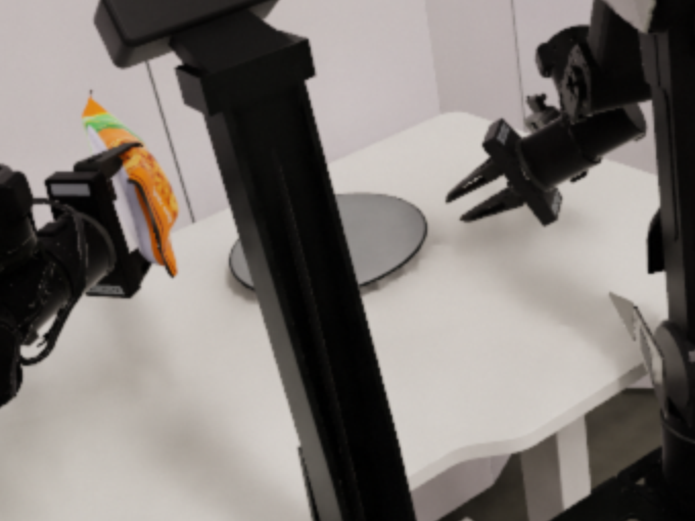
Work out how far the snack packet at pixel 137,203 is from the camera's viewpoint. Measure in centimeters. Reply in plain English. It's 78.3 cm away.
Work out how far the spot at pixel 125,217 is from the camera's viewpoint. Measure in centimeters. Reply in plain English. It's 83.5 cm away.
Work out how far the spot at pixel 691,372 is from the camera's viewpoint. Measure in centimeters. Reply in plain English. It's 76.1 cm away.
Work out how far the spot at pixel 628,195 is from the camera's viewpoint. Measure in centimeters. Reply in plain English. It's 110.1 cm away.
